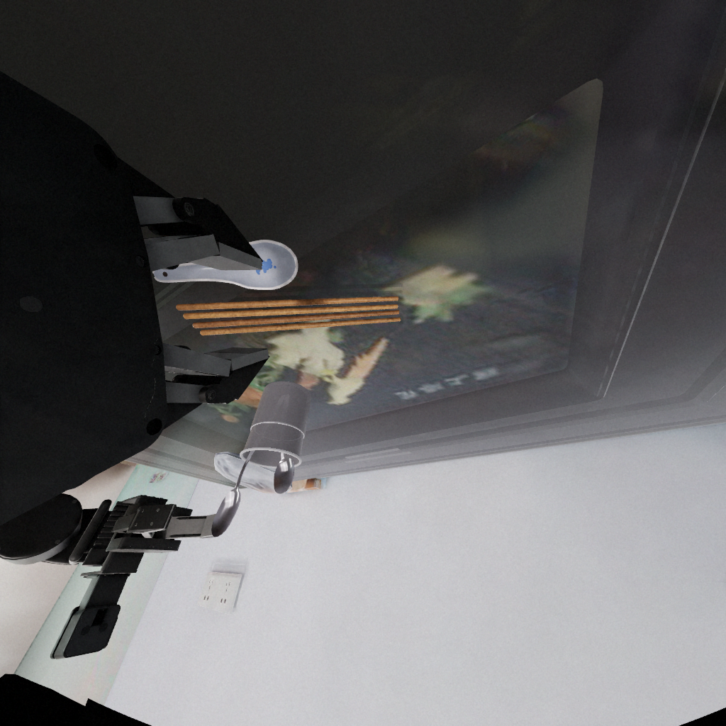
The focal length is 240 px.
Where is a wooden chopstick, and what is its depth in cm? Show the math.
Location: (316, 300)
Endpoints: (175, 307), (398, 298)
Size in the image = sqrt((398 - 175)**2 + (307 - 298)**2) = 223 px
True size ~ 23.8 cm
Depth = focal length * true size / size in the image = 240 * 23.8 / 223 = 25.6 cm
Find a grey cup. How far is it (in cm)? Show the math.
Location: (283, 398)
Endpoints: (269, 467), (282, 380)
Size in the image = sqrt((282 - 269)**2 + (467 - 380)**2) = 88 px
True size ~ 13.1 cm
Depth = focal length * true size / size in the image = 240 * 13.1 / 88 = 35.7 cm
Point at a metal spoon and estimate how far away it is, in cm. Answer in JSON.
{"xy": [287, 473], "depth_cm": 30.4}
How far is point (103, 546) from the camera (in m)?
0.374
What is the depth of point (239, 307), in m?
0.256
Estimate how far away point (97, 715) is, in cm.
0.9
